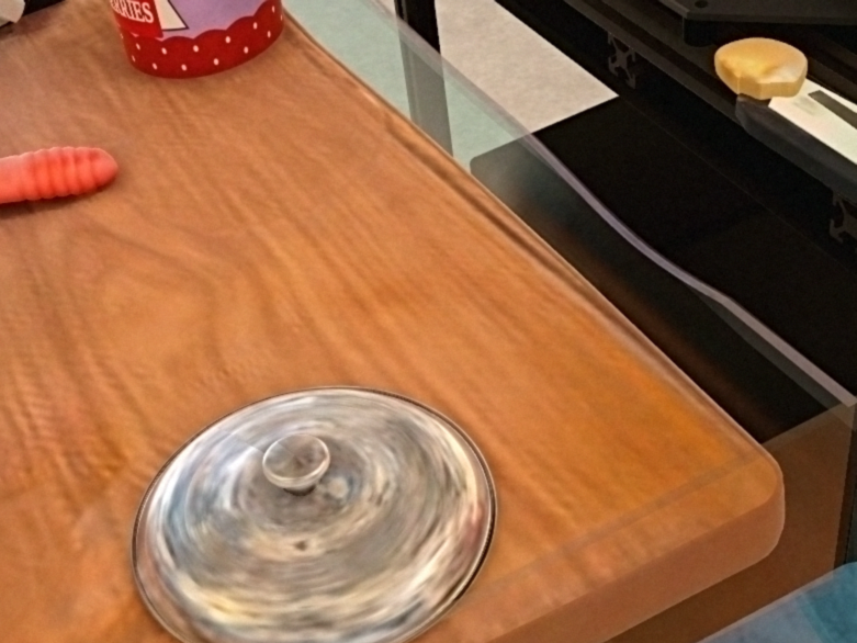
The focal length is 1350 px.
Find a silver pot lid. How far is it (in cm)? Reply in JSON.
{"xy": [230, 539], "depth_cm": 32.4}
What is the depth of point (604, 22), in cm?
55.9
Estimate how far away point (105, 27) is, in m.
0.563
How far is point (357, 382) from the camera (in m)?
0.376
